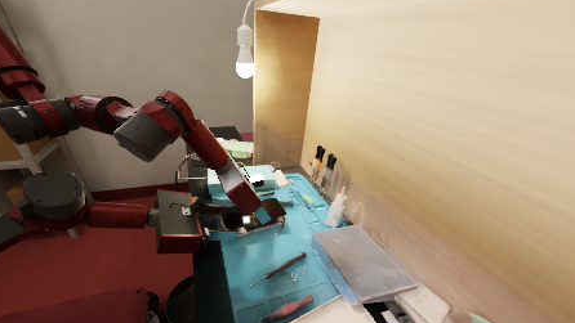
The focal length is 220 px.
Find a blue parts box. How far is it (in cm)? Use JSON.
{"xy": [351, 297], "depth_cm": 39.8}
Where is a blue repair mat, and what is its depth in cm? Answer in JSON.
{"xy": [263, 243], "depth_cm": 51.8}
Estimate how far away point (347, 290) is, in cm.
40.8
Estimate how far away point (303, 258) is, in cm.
48.2
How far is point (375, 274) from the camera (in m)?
0.416
